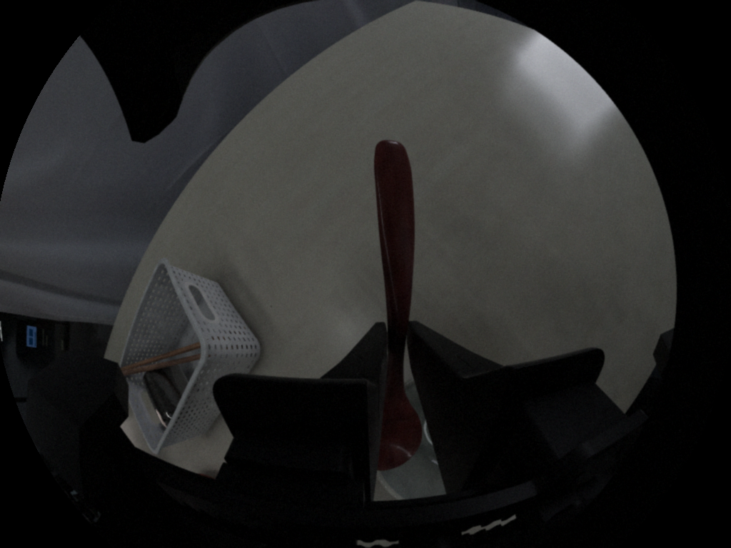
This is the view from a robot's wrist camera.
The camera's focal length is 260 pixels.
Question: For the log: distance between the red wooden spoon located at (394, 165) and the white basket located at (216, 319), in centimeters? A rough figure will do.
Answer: Roughly 23 cm in a straight line.

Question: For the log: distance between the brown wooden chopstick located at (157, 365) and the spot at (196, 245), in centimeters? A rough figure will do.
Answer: Roughly 19 cm in a straight line.

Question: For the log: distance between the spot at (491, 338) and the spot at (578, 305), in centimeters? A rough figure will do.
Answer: Roughly 9 cm in a straight line.

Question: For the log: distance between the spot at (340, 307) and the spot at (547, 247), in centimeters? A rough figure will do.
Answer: Roughly 21 cm in a straight line.

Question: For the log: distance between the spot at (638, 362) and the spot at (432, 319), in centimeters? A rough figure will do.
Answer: Roughly 23 cm in a straight line.

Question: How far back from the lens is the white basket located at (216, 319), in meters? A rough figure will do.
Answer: It's about 0.23 m away.

